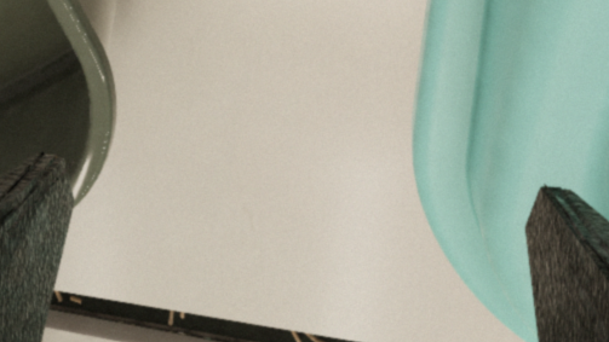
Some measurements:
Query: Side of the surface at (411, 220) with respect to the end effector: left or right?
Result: Hmm, right.
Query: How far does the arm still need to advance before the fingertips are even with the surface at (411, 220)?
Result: That'd be 123 mm.
